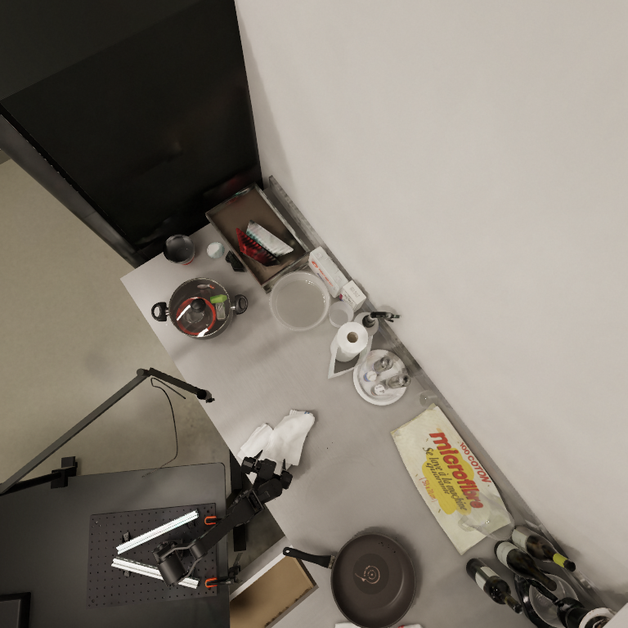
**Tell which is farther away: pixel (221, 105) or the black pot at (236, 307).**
The black pot at (236, 307)

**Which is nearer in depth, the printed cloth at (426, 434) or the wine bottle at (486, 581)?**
The wine bottle

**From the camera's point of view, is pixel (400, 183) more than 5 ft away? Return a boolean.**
False

